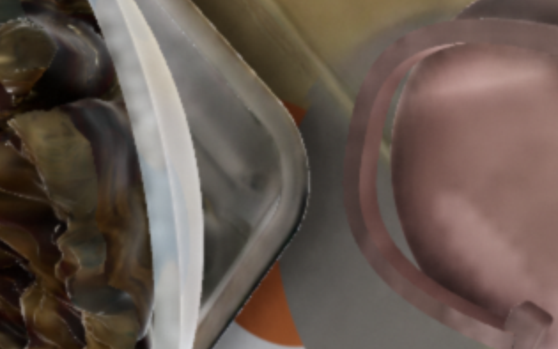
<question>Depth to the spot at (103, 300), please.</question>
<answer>~14 centimeters</answer>
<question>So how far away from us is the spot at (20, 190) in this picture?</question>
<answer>~15 centimeters</answer>
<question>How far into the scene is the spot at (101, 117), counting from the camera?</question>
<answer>~14 centimeters</answer>
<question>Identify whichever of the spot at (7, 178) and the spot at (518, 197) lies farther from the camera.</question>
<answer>the spot at (518, 197)</answer>
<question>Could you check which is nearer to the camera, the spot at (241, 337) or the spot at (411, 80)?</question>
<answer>the spot at (411, 80)</answer>
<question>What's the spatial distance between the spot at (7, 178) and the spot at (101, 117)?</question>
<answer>~2 centimeters</answer>
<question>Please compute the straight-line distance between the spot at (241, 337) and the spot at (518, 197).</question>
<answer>~25 centimeters</answer>
